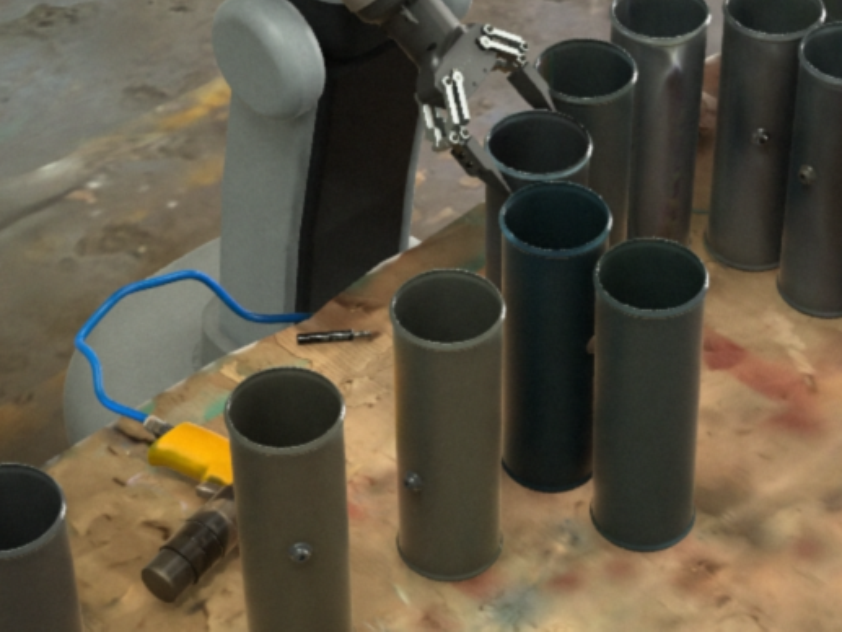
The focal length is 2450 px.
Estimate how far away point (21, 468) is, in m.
1.75
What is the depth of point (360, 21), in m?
2.55
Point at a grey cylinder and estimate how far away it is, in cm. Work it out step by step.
Position in the image: (461, 362)
Opposite edges: (396, 425), (501, 425)
Size in the image = 501 - 396 = 105 px
Actual size ≈ 8.2 cm
Depth = focal length * actual size / size in the image = 2450 * 8.2 / 105 = 191.3 cm
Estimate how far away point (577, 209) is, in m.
1.97
